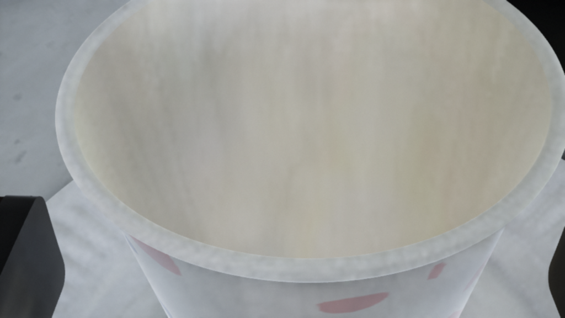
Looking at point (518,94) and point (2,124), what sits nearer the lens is point (518,94).
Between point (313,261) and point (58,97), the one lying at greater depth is point (58,97).
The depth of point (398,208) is 18.0 cm.
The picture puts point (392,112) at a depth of 16.5 cm.
